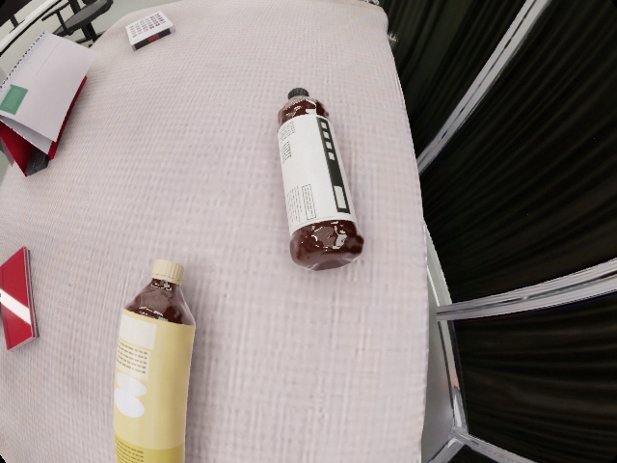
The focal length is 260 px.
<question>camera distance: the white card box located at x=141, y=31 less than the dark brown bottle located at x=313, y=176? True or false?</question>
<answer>False.</answer>
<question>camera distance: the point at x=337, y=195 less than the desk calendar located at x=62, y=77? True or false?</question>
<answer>True.</answer>
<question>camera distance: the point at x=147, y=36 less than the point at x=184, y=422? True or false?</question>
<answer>False.</answer>
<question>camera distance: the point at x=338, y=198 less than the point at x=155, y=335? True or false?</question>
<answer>False.</answer>
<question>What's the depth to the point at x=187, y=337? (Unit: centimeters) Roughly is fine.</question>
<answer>17 cm.</answer>
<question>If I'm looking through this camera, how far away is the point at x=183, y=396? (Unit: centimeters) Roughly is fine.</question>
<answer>16 cm.</answer>
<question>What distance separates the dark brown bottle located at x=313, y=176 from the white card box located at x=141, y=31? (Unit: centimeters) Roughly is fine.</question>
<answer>55 cm.</answer>
